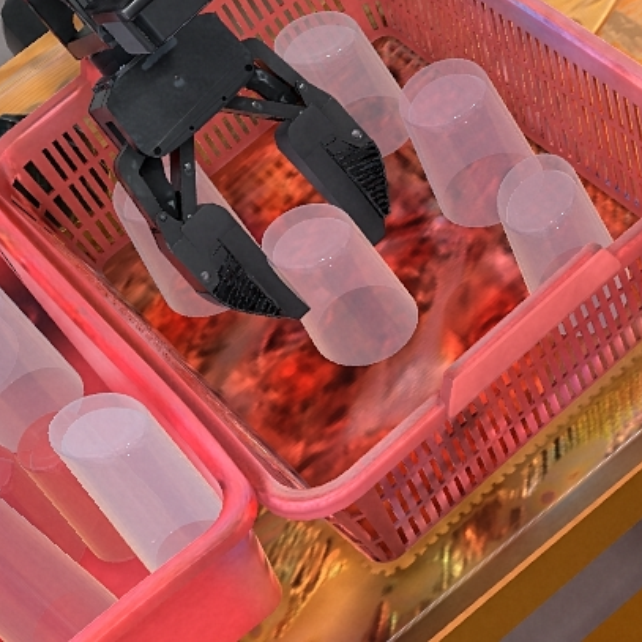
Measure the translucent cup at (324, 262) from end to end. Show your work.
Actual size ≈ 10.3 cm
Edge pixels: (289, 209), (388, 357)
Size in the image = sqrt((388 - 289)^2 + (357 - 209)^2) = 178 px
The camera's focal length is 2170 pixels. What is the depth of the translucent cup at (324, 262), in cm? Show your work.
Depth = focal length * actual size / size in the image = 2170 * 10.3 / 178 = 125.6 cm
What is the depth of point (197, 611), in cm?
110.9
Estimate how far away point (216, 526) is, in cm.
106.0
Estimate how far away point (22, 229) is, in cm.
125.6
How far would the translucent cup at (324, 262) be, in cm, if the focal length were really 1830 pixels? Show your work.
Depth = focal length * actual size / size in the image = 1830 * 10.3 / 178 = 105.9 cm
